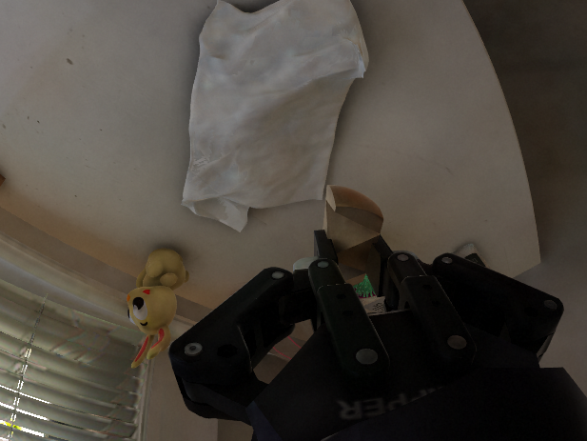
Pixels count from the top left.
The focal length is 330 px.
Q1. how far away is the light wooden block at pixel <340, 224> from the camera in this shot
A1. 155 mm.

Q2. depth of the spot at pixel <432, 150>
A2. 256 mm.

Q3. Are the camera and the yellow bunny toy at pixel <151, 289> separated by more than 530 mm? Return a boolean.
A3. False

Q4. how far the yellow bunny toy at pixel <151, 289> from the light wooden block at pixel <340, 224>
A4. 225 mm.

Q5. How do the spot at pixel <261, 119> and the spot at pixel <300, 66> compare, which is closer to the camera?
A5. The spot at pixel <300, 66>.

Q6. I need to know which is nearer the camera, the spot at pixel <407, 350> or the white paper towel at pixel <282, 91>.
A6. The spot at pixel <407, 350>.

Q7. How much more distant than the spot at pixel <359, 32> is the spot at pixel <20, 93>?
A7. 27 mm.

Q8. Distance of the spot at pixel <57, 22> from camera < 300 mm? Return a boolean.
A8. True

